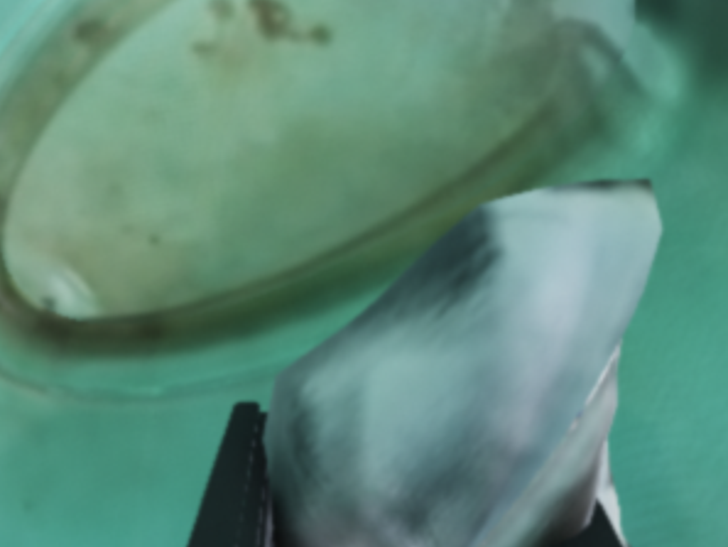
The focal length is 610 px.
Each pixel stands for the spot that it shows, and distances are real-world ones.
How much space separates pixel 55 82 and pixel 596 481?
21.5 centimetres

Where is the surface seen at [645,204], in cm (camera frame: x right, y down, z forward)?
(3.2, -0.8, 6.4)

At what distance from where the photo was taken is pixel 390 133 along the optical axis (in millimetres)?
222

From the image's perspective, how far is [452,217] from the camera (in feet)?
0.811

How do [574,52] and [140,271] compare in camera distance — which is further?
[140,271]

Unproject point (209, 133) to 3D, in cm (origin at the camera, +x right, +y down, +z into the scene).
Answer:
(-5.7, -5.3, 21.6)

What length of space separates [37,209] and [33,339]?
0.072 meters

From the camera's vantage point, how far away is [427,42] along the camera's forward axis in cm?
20.1

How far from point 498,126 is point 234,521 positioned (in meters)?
0.193

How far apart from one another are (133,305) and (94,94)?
4.07 inches

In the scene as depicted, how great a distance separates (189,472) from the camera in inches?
9.29

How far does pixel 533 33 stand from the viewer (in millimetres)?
200

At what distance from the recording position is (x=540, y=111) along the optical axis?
0.220 m

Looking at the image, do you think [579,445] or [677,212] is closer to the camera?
[579,445]

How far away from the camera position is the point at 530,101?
0.217 meters

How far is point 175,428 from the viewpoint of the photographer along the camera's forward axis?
250 millimetres

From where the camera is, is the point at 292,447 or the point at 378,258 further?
the point at 378,258
